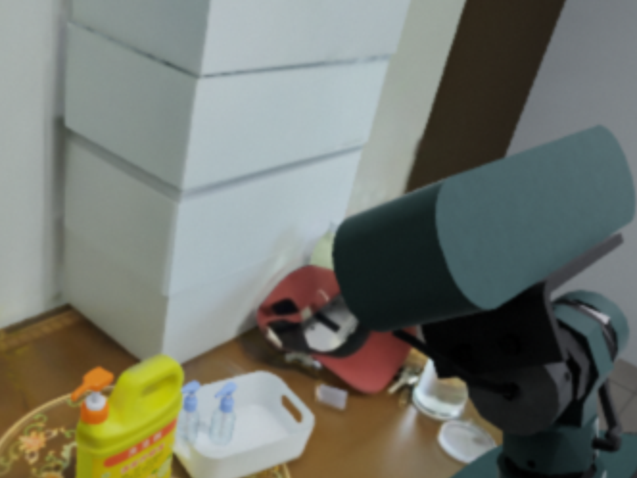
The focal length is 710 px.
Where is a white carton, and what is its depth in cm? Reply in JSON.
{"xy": [311, 112], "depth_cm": 115.4}
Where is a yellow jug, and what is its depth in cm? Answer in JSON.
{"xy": [141, 442], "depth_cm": 86.1}
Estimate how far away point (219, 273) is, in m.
1.184
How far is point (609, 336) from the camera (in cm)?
27.0
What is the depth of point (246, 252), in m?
1.213
